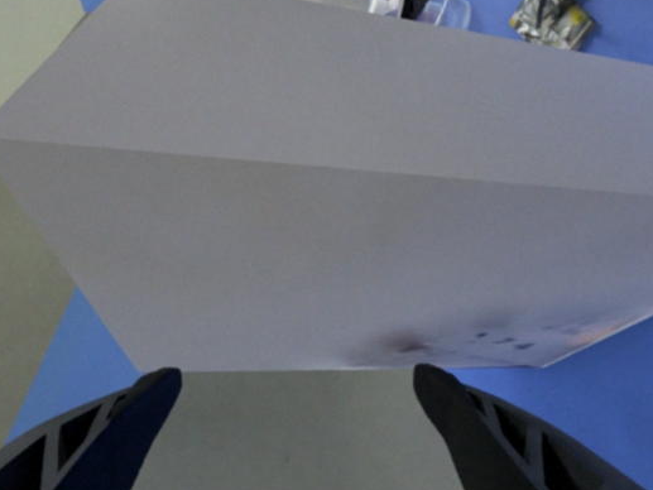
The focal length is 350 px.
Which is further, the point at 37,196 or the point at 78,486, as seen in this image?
the point at 37,196

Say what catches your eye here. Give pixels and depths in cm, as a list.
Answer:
- white box [350, 200]: 10.9 cm

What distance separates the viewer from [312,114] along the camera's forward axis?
11.2cm

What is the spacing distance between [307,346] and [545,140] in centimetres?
15.2

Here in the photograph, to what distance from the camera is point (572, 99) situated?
6.14 inches

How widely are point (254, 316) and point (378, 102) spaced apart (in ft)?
0.36

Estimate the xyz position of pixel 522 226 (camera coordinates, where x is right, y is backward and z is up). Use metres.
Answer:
(0.069, -0.129, 0.006)

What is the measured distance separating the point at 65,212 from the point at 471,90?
0.495 ft

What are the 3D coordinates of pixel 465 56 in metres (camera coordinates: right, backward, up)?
(0.063, -0.163, 0.085)

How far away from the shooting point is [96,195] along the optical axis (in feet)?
0.32

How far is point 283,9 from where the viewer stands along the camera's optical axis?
0.515ft

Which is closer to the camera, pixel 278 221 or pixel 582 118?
pixel 278 221

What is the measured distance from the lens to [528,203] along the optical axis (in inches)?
4.68

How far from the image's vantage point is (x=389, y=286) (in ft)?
0.51

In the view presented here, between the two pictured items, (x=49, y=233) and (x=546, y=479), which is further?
(x=49, y=233)

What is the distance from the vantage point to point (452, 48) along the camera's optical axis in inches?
6.51

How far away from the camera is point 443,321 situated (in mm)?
192

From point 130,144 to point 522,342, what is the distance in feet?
0.79
